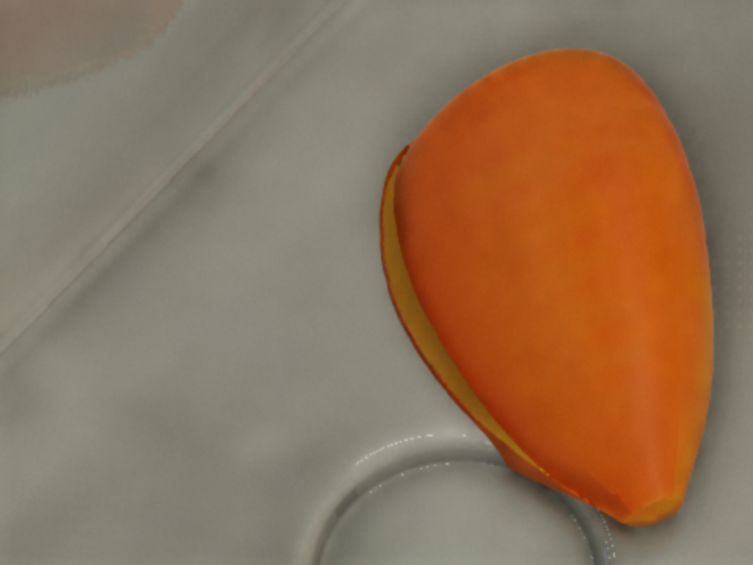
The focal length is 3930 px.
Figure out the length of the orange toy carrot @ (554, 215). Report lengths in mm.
63 mm
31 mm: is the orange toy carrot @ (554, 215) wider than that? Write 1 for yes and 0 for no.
1
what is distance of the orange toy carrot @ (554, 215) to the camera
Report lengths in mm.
523 mm
